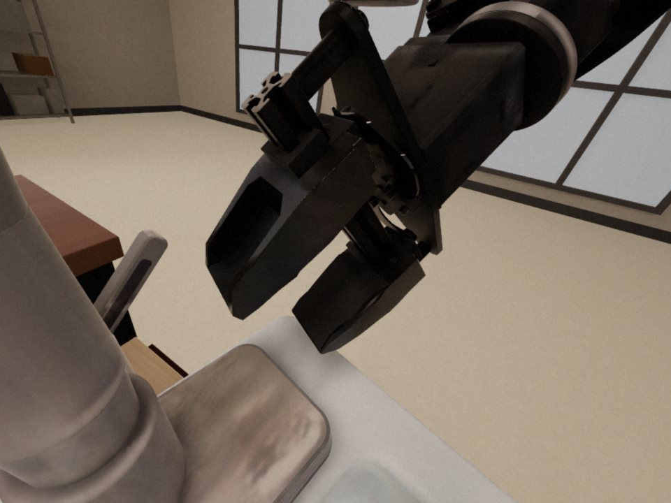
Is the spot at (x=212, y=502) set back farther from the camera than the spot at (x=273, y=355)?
no
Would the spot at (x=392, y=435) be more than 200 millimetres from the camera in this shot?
no
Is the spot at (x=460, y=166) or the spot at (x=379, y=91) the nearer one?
The spot at (x=379, y=91) is closer to the camera.
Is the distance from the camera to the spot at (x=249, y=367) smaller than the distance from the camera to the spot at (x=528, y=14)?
no
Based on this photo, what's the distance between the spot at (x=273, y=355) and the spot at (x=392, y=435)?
My estimate is 60 millimetres.
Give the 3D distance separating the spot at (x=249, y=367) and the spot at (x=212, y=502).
Somewhere around 45 millimetres.
